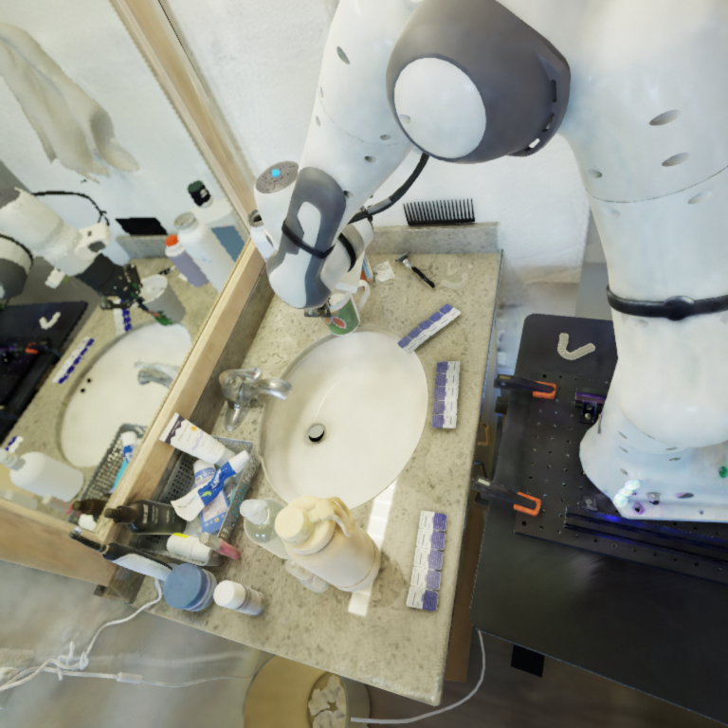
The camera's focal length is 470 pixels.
As for the beige bottle at (363,555) and the toiletry basket at (253,465), the farther away is the toiletry basket.
The camera sees the purple white packet strip at (432,581) at a depth of 729 mm.
The camera sees the point at (70,700) at a depth of 760 mm.
A straight line from the purple white packet strip at (432,581) to the point at (373,525) would be 135 mm long.
Relative to the camera, the point at (110,417) sits at a depth of 786 mm.
The z-distance from the camera to the point at (373,525) is 807 mm.
The distance between the camera and the point at (15,487) comes out to 650 mm.
